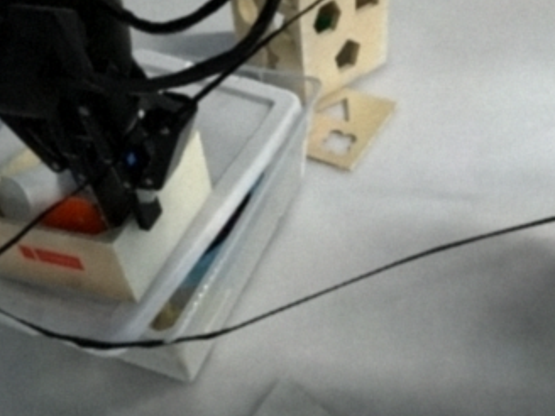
**what is distance of the surface at <356, 107> to the camera
Use mm.**
Depth: 780 mm.

**Which is more close to camera, the surface at <144, 293> or the surface at <220, 17>?**
The surface at <144, 293>, I think.

**Find the distance between the surface at <466, 203> and the camera. Use mm.**
The camera is 656 mm from the surface at <466, 203>.

**What distance is the surface at <4, 268> from the camera at? Use mm.**
About 475 mm from the camera.

**Camera-to-surface at <212, 124> range? Use mm.**
Approximately 605 mm.

